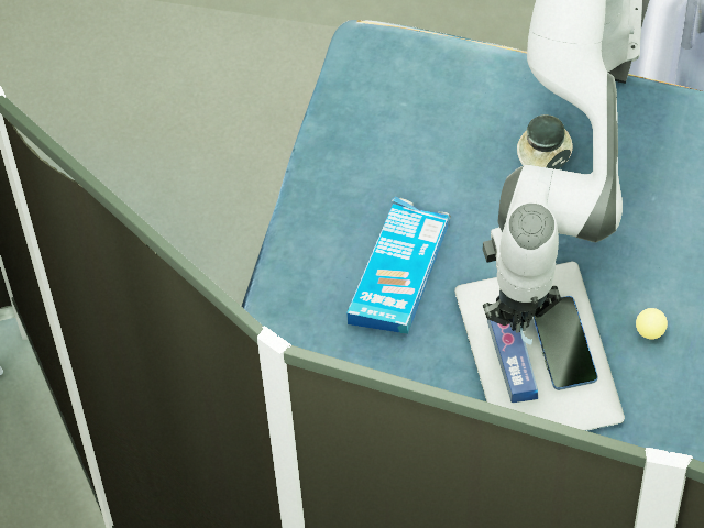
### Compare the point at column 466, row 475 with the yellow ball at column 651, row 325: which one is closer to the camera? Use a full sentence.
For the point at column 466, row 475 versus the yellow ball at column 651, row 325, closer to the camera is the point at column 466, row 475.

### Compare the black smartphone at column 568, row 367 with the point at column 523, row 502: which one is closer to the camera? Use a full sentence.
For the black smartphone at column 568, row 367 versus the point at column 523, row 502, closer to the camera is the point at column 523, row 502.

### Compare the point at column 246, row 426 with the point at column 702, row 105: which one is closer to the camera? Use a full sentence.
For the point at column 246, row 426 versus the point at column 702, row 105, closer to the camera is the point at column 246, row 426.

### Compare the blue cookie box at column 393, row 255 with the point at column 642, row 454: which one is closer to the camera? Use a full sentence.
For the blue cookie box at column 393, row 255 versus the point at column 642, row 454, closer to the camera is the point at column 642, row 454.

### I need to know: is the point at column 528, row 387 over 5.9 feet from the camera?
Yep

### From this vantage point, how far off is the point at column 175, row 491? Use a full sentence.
The camera is separated from the point at column 175, row 491 by 14.2 feet.

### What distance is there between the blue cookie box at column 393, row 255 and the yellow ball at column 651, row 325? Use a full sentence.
The estimated distance from the yellow ball at column 651, row 325 to the blue cookie box at column 393, row 255 is 1.5 feet.

